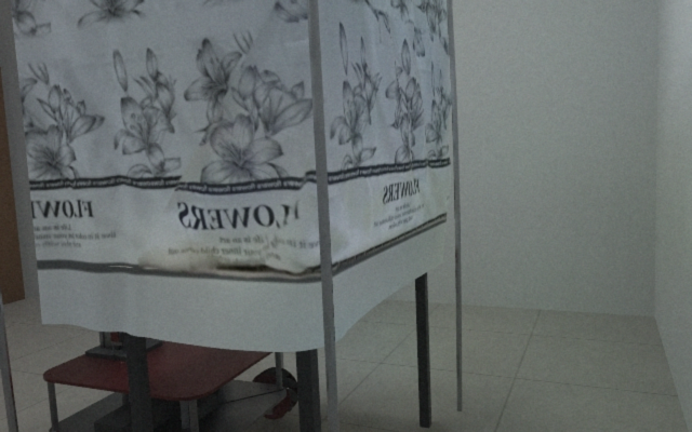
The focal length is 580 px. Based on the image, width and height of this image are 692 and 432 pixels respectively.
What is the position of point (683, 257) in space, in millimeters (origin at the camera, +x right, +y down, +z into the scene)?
(1191, 147, 2055)

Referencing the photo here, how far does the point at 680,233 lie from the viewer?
2.142 metres

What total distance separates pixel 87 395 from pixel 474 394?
1.607 m

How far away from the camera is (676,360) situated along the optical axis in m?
2.256

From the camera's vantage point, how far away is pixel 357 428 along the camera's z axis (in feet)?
6.772

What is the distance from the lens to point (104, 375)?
5.714ft

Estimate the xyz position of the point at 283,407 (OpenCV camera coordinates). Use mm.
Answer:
(-222, 687, 2087)

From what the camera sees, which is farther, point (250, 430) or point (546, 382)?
point (546, 382)

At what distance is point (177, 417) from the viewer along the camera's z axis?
183.8cm

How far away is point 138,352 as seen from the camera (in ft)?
4.612

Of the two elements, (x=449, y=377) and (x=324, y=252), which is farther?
(x=449, y=377)

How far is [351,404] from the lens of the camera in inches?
88.99

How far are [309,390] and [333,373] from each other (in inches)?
8.04

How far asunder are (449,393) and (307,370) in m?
1.272

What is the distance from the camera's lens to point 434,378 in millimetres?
2479

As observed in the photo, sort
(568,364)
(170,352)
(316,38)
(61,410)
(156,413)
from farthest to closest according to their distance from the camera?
(568,364)
(61,410)
(170,352)
(156,413)
(316,38)

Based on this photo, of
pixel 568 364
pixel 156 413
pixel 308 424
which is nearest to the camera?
pixel 308 424

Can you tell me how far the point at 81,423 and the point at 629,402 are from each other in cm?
191.8

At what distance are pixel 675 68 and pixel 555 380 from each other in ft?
4.410

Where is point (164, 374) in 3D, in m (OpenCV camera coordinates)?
(-0.537, 0.469, 1.728)

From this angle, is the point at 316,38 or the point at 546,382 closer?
the point at 316,38

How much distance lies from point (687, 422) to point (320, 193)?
1.702 metres

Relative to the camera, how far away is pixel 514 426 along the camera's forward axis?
2028 mm
